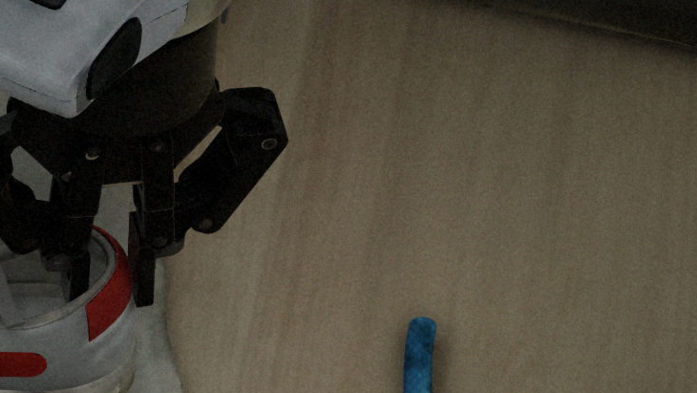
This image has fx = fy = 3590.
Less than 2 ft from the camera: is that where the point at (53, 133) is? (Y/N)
N

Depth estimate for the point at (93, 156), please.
Somewhere near 4.5 ft.

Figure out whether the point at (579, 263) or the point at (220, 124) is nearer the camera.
the point at (220, 124)

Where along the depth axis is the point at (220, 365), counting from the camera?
The camera is 5.2 ft from the point at (220, 365).

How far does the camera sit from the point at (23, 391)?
Around 4.8 ft.

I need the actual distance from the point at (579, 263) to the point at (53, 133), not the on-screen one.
Best guess: 1.1 ft.

